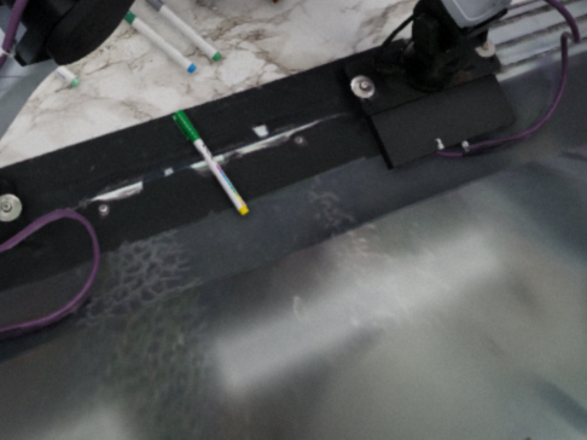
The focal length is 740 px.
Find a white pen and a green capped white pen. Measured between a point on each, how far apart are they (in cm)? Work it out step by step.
White pen: at (205, 47), depth ≈ 88.6 cm
Green capped white pen: at (204, 155), depth ≈ 84.7 cm
Difference in the image plane ≈ 12.8 cm
Depth difference = 88.6 - 84.7 = 3.9 cm
Straight-line distance = √(difference in the image plane² + depth difference²) = √(12.8² + 3.9²) = 13.4 cm
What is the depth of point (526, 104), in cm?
95.5
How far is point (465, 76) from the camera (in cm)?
92.5
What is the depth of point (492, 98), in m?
0.93
